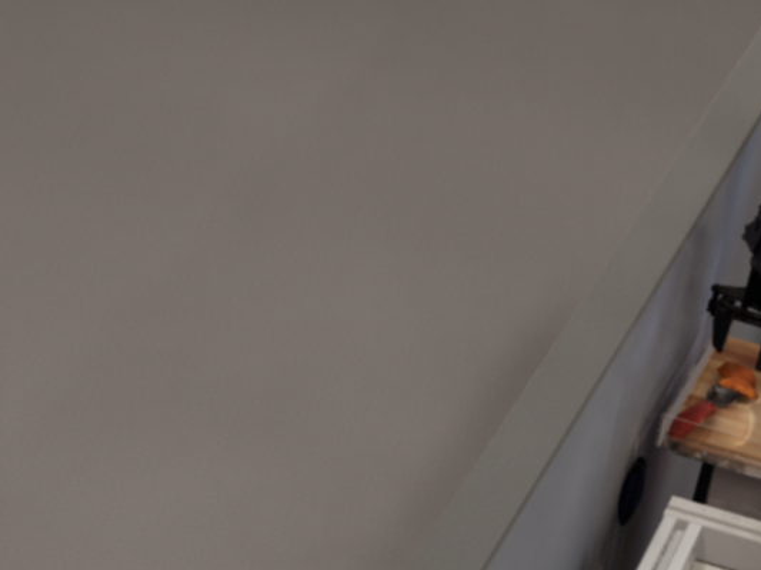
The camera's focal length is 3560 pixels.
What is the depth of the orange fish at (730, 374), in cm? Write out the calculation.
Actual size: about 4.6 cm
Edge pixels: (716, 368), (754, 385)
Size in pixels = sqrt((754 - 716)^2 + (385 - 368)^2) = 42 px
Depth = focal length * actual size / size in pixels = 3560 * 4.6 / 42 = 389.9 cm
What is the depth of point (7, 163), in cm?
518.7
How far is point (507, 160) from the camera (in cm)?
548.3
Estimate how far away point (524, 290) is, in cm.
509.4
